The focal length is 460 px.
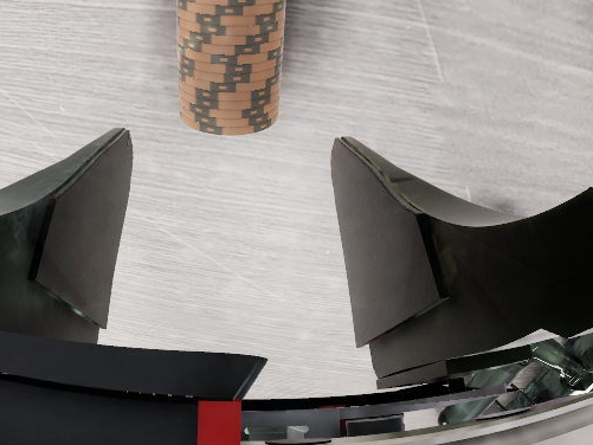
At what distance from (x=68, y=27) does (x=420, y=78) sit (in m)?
0.156

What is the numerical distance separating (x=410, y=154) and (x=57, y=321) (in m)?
0.165

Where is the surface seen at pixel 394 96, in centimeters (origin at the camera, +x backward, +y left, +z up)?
(-18.9, -4.3, 5.3)

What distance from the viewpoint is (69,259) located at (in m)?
0.091

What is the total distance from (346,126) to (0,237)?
0.159 metres

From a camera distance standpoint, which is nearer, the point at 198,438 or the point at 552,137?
the point at 198,438

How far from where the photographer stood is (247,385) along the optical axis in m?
0.031

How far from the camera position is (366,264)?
11.6 cm

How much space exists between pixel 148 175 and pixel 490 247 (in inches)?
7.39

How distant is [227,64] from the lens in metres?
0.142

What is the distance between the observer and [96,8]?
6.47 inches

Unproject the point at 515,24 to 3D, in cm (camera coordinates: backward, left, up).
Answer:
(-16.7, -9.6, 7.9)

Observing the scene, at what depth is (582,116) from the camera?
0.192 meters

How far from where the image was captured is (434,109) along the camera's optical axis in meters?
0.192

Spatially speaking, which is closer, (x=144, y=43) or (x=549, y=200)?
(x=144, y=43)

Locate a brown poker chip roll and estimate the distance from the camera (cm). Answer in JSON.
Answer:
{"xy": [246, 21], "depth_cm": 13.4}

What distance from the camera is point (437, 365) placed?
0.268 feet

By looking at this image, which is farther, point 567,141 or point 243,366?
point 567,141
